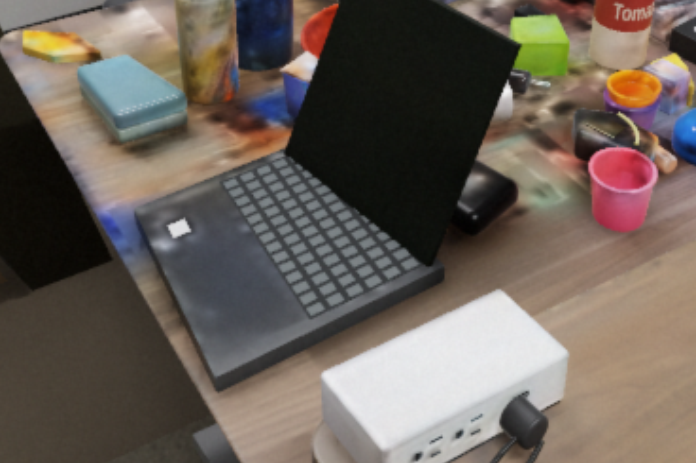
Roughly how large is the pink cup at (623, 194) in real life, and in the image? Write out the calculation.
True size: about 8.0 cm
Opposite edges: (623, 147), (623, 231)
Size in pixels = 231 - 147 = 84 px
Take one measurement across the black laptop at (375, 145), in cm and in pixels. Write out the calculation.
True size: about 36.2 cm
Opposite edges: (195, 349), (483, 24)
Size in pixels = sqrt((483 - 195)^2 + (349 - 24)^2) = 434 px
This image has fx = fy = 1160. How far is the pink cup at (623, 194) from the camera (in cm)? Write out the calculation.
Distance from the camera = focal length * true size / size in pixels = 1160 * 8.0 / 84 = 110.5 cm
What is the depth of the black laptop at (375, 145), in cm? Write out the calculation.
Distance from the camera = focal length * true size / size in pixels = 1160 * 36.2 / 434 = 96.8 cm
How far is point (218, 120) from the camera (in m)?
1.220
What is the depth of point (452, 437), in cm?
69.2
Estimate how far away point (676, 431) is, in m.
0.731
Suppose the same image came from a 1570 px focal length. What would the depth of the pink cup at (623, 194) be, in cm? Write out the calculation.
Distance from the camera = focal length * true size / size in pixels = 1570 * 8.0 / 84 = 149.5 cm
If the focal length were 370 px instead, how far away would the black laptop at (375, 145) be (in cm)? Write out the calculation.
Distance from the camera = focal length * true size / size in pixels = 370 * 36.2 / 434 = 30.9 cm
